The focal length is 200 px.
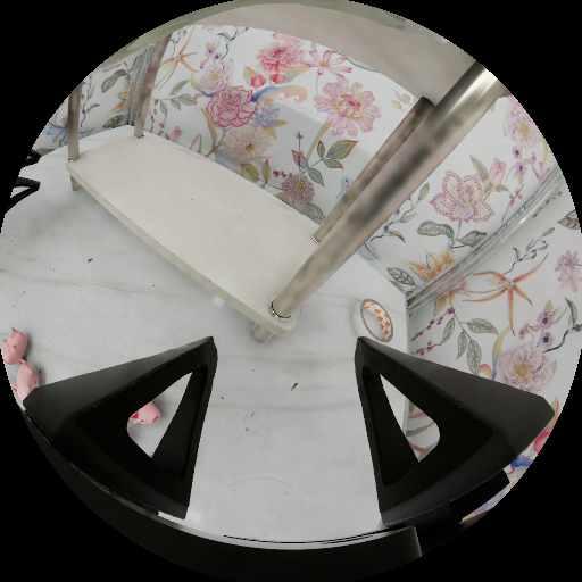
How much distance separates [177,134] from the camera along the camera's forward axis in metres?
0.442

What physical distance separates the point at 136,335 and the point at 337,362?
267mm

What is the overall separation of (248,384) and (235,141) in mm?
568

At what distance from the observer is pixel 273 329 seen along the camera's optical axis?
20.1cm

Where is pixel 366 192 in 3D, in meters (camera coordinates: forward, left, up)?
(0.104, -0.044, 0.057)

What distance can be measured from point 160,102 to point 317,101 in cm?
53.0

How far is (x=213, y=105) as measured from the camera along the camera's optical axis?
1.213 feet

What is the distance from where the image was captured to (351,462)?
0.200m

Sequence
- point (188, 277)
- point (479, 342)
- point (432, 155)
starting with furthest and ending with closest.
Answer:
point (479, 342) > point (188, 277) > point (432, 155)

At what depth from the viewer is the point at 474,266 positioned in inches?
14.96

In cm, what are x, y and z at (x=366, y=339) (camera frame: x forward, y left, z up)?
(7.8, -3.1, -2.0)

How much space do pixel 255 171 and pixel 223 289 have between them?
1.435 ft

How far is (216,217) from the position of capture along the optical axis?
0.237 metres

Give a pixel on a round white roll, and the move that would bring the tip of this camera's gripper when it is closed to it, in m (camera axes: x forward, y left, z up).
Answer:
(364, 329), offset (0.234, -0.124, -0.037)

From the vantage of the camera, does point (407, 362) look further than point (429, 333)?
No

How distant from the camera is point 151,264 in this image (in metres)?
0.227

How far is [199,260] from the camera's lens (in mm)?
191

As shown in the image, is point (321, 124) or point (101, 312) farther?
point (321, 124)
